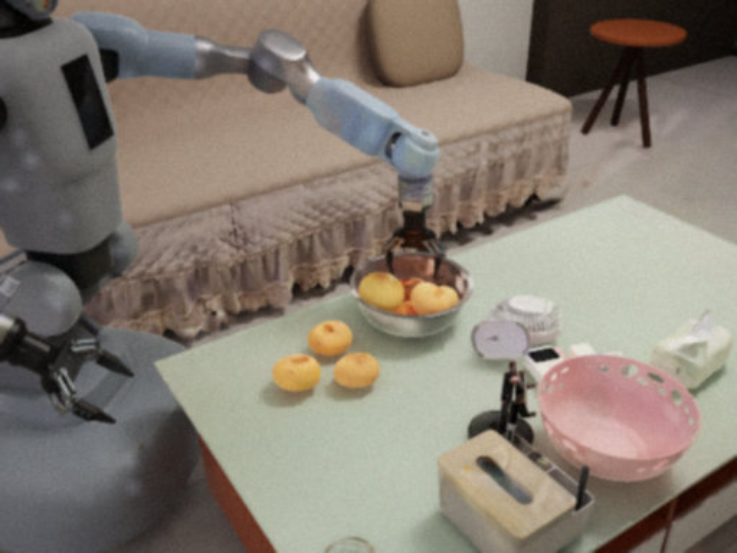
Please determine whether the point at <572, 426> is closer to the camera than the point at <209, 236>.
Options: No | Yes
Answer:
Yes
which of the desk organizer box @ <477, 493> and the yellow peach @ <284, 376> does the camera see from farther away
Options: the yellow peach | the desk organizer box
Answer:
the yellow peach
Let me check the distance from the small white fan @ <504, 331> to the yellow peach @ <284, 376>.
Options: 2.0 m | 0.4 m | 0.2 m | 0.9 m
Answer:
0.4 m
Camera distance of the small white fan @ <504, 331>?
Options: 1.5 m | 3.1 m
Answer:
1.5 m
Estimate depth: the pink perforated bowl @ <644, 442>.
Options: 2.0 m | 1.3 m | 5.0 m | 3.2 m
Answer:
1.3 m
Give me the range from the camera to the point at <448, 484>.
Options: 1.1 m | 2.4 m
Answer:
1.1 m
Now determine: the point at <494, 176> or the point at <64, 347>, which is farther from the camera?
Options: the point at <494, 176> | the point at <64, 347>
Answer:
the point at <494, 176>
